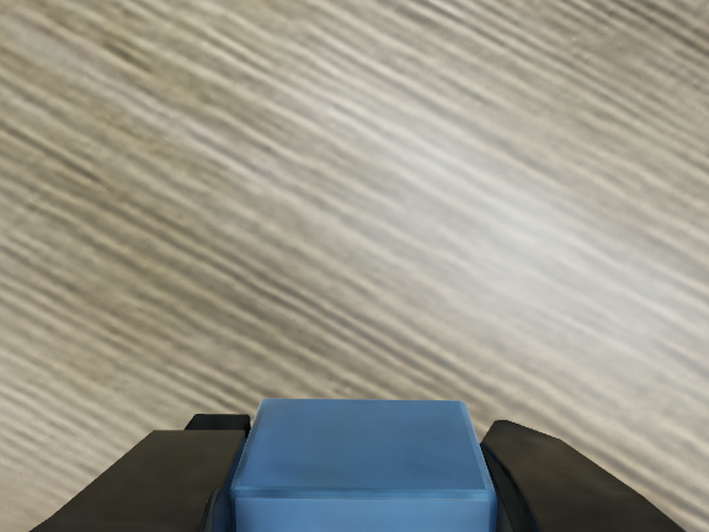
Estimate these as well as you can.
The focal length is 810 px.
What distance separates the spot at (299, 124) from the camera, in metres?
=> 0.17 metres.
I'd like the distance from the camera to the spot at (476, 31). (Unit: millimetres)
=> 163 millimetres.
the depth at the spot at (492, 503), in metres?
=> 0.09 metres.
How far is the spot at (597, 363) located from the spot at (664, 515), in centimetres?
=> 10 centimetres.
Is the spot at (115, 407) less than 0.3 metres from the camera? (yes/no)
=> Yes.
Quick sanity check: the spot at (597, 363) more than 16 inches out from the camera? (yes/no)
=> No.
